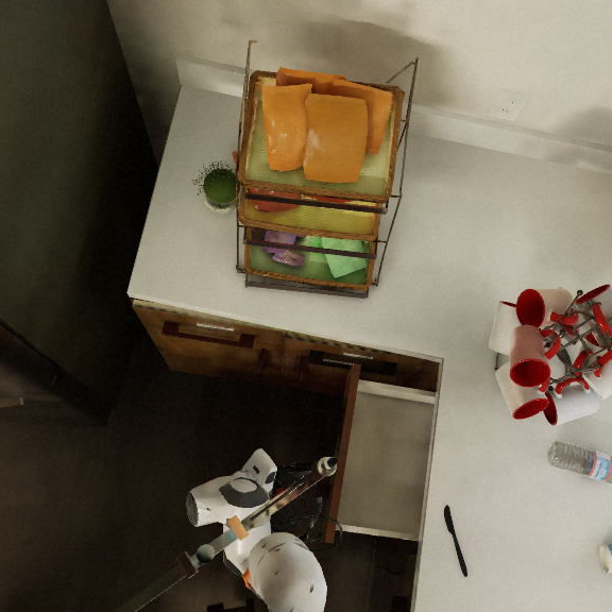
**Question:** Between the orange chip bag at (286, 143) and the mug at (524, 364), how far is it?
**Answer:** approximately 2ft

**Question:** Is the orange chip bag at (286, 143) small enough across to fit a 0.6ft opening?
**Answer:** yes

**Question:** Please tell me the depth of the orange chip bag at (286, 143) as seen from the camera.
**Answer:** approximately 5ft

